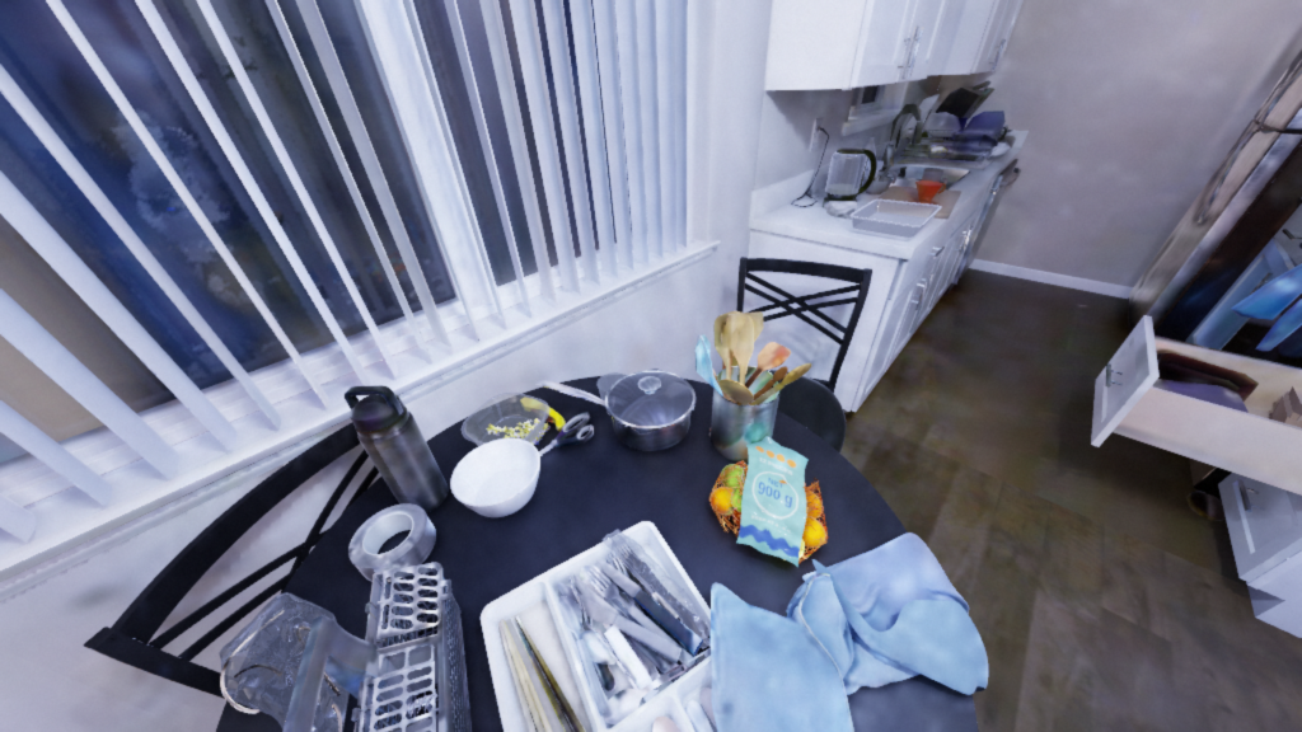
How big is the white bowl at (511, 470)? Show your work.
Actual size ≈ 16.2 cm
Edges: (451, 477), (537, 477)
Size in the image = 537 − 451 = 86 px
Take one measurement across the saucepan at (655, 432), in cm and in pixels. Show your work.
Actual size ≈ 16.0 cm
Edges: (614, 431), (686, 433)
Size in the image = √((686 − 614)² + (433 − 431)²) = 72 px
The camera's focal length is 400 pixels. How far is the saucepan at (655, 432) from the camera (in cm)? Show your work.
Depth = focal length × actual size ÷ size in the image = 400 × 16.0 ÷ 72 = 88.9 cm
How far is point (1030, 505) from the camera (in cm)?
156.1
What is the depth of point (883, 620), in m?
0.593
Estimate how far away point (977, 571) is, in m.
1.366
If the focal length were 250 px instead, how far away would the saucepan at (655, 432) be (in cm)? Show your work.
Depth = focal length × actual size ÷ size in the image = 250 × 16.0 ÷ 72 = 55.6 cm
